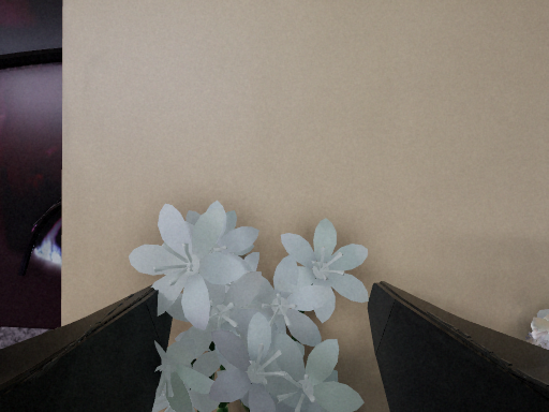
1. Relative to my fingertips, how far to the side is the spot at column 11, row 244?
A. right 26.6 centimeters
B. left 26.6 centimeters
B
2. Determine the left-right offset of the spot at column 46, row 97 from the fingertips.
A. right 22.7 centimeters
B. left 22.7 centimeters
B
3. Is the gripper to the left of the spot at column 28, row 207 in the image?
A. No
B. Yes
A
4. How far forward, along the gripper's axis, is the spot at column 46, row 97 from the tips of the jaws?
A. 20.7 centimeters
B. 8.8 centimeters
C. 31.7 centimeters
D. 13.5 centimeters
C
5. How far is it, along the gripper's heading, from the fingertips to the spot at column 11, row 244?
A. 33.8 centimeters
B. 22.3 centimeters
B
6. Along the gripper's forward direction, how far do the fingertips have left to the spot at column 28, row 207?
A. 143.9 centimeters
B. 79.9 centimeters
C. 24.6 centimeters
D. 44.4 centimeters
C
